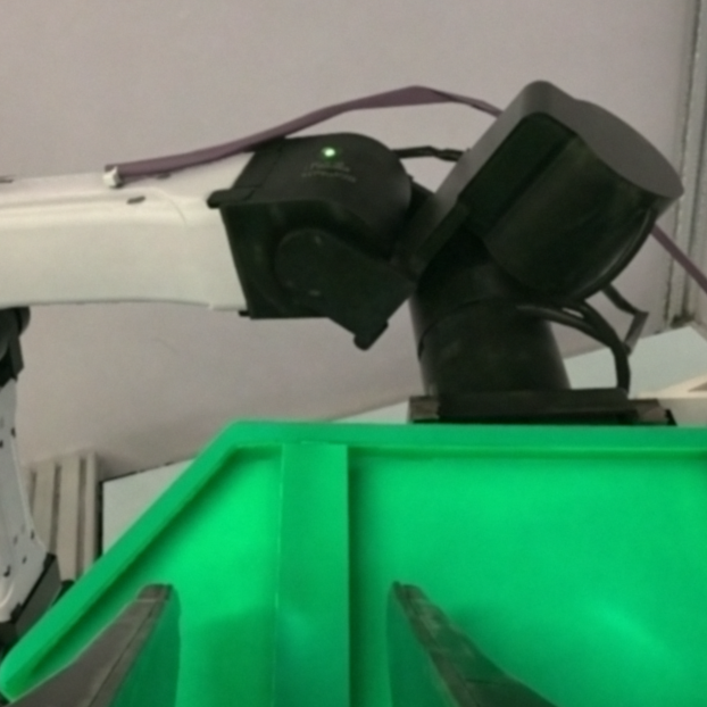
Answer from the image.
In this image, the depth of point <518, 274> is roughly 32.3 centimeters.
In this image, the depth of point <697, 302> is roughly 102.1 centimeters.
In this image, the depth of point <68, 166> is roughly 77.6 centimeters.
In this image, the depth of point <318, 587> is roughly 14.8 centimeters.
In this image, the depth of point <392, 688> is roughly 13.4 centimeters.
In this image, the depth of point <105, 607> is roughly 15.6 centimeters.
